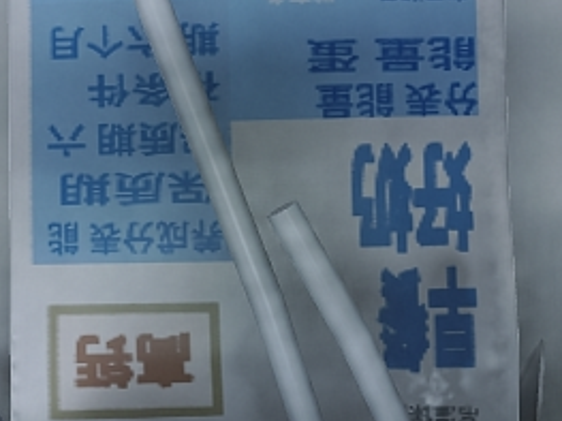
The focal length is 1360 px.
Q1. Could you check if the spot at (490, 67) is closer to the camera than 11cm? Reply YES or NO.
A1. NO

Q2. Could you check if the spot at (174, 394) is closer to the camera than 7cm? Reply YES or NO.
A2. NO

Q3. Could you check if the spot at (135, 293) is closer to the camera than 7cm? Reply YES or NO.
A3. NO

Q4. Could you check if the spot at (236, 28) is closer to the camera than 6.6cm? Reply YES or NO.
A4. NO

